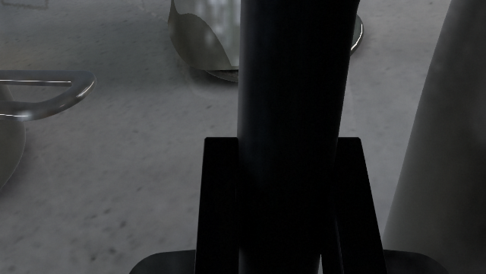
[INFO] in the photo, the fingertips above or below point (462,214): above
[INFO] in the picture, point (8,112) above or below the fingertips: above
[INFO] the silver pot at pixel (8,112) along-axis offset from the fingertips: 4.3 cm
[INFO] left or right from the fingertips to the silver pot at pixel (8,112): left
